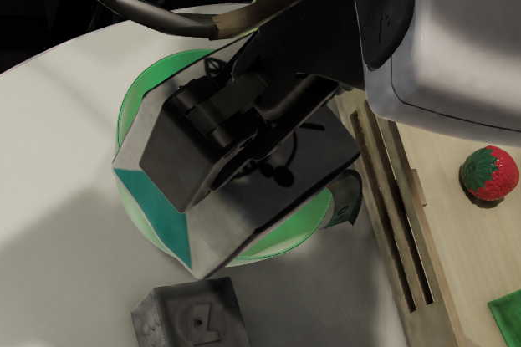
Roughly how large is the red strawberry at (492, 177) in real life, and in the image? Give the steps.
True size ≈ 4.6 cm
Opposite edges: (475, 151), (505, 195)
Apparent size = √((505 - 475)² + (195 - 151)²) = 53 px
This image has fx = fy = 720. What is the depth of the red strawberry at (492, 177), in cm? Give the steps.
Distance from the camera = focal length · true size / apparent size = 720 · 4.6 / 53 = 62.5 cm
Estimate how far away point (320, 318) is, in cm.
54.4
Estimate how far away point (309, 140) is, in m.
0.332
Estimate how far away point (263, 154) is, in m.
0.277
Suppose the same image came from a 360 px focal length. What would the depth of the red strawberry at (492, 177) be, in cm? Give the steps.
Distance from the camera = focal length · true size / apparent size = 360 · 4.6 / 53 = 31.2 cm
